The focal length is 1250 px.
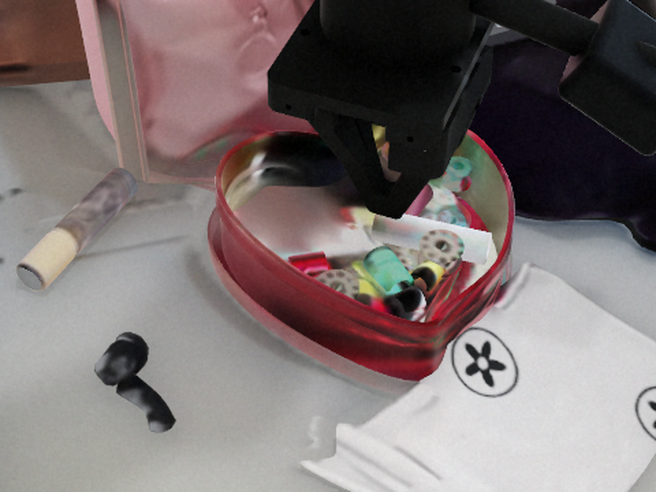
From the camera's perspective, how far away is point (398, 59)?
1.430 ft

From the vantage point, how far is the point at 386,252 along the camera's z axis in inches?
20.41

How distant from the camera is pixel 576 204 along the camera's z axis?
574mm

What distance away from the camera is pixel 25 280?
21.40 inches

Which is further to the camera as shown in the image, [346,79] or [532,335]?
[532,335]

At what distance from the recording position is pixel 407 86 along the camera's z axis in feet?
1.417

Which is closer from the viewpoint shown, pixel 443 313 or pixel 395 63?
pixel 395 63

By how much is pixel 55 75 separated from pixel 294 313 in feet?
0.695

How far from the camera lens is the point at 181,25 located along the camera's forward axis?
1.737 ft

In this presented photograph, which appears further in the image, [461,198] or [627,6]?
[461,198]

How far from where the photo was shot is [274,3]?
1.717 ft

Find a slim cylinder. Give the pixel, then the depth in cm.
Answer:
(73, 231), 55.2 cm

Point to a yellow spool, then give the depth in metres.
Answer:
(435, 274), 0.517 metres

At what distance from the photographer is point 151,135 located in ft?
1.912

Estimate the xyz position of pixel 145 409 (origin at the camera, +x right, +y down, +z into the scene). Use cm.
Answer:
(-7.3, 6.5, 49.5)

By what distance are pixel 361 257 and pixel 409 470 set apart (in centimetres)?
9.9

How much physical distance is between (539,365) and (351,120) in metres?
0.126

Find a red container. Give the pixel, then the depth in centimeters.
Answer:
(267, 316), 52.4 centimeters

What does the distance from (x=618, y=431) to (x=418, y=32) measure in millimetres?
178

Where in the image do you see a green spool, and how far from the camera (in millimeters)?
(388,268), 512 millimeters

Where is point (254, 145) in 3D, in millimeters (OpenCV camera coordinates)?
(-32, -45, 553)
